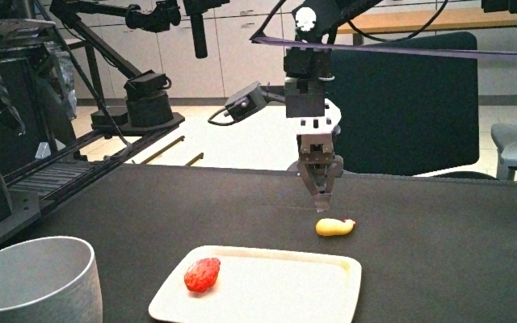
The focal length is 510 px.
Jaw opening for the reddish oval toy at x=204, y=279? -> Somewhere near 34 mm.
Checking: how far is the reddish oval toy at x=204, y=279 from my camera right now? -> Roughly 578 mm from the viewpoint.
